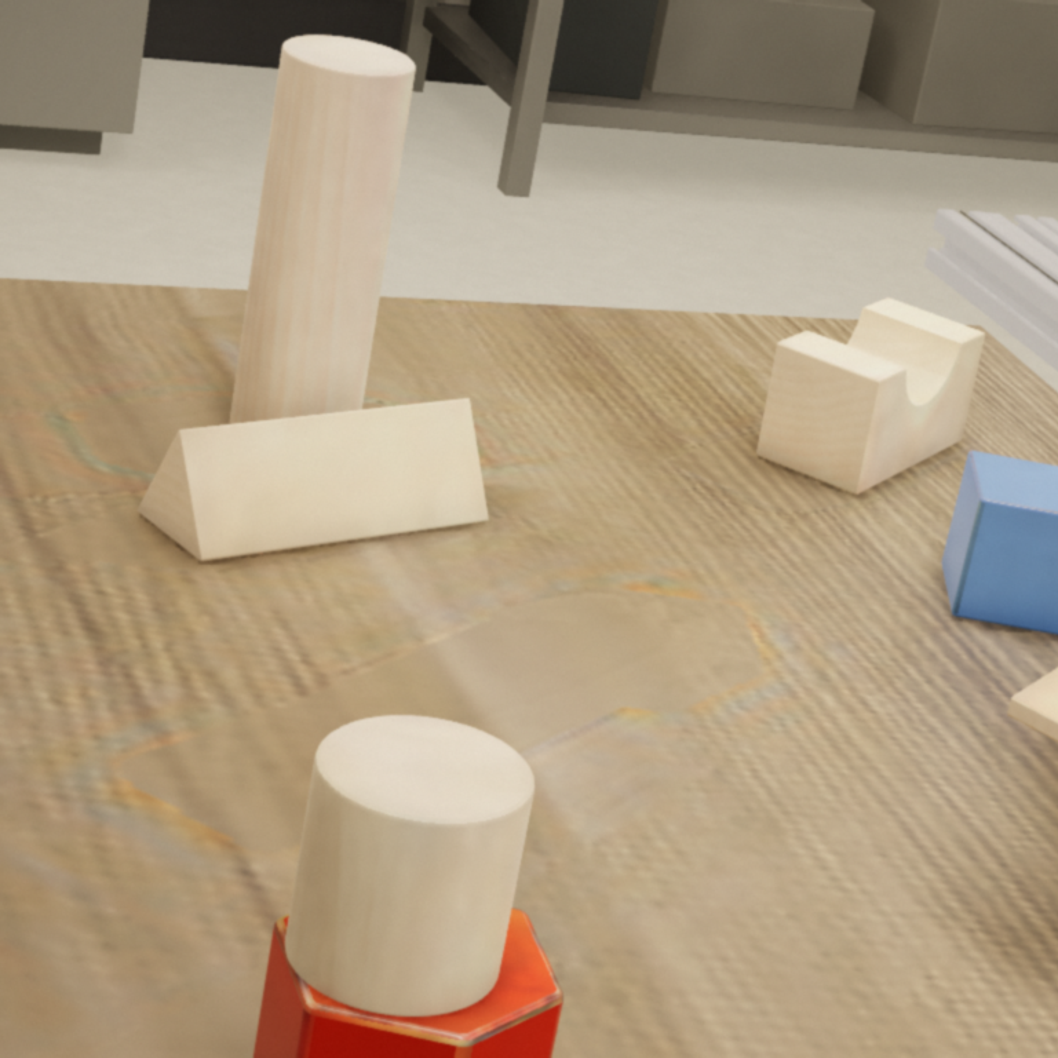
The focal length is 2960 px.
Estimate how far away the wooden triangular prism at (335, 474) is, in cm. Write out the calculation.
Real span ≈ 7.6 cm
Opposite edges: (142, 502), (477, 455)
Apparent span = √((477 - 142)² + (502 - 455)²) = 338 px
Depth = focal length × real span / apparent span = 2960 × 7.6 / 338 = 66.6 cm
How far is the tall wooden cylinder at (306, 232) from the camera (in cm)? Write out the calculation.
Real span ≈ 2.9 cm
Opposite edges: (256, 226), (388, 244)
Apparent span = √((388 - 256)² + (244 - 226)²) = 133 px
Depth = focal length × real span / apparent span = 2960 × 2.9 / 133 = 64.5 cm
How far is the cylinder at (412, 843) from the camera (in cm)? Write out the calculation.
Real span ≈ 4.1 cm
Opposite edges: (384, 1015), (433, 717)
Apparent span = √((433 - 384)² + (1015 - 717)²) = 302 px
Depth = focal length × real span / apparent span = 2960 × 4.1 / 302 = 40.2 cm
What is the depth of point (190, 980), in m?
0.47
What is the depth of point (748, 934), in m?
0.51
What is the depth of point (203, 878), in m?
0.49
